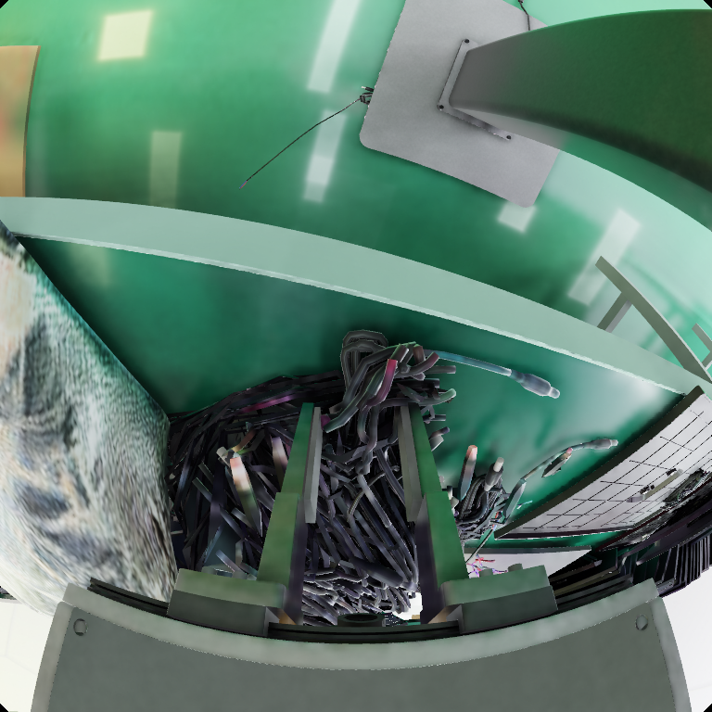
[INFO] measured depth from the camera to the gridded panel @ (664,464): 24 centimeters.
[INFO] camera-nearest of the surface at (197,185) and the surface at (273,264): The surface at (273,264).
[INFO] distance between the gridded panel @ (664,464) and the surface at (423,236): 79 centimeters.
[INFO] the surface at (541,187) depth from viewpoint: 76 centimeters.
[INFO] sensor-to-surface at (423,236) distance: 88 centimeters.
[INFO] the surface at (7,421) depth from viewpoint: 7 centimeters.
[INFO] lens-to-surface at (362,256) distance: 15 centimeters.
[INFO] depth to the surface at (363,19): 50 centimeters.
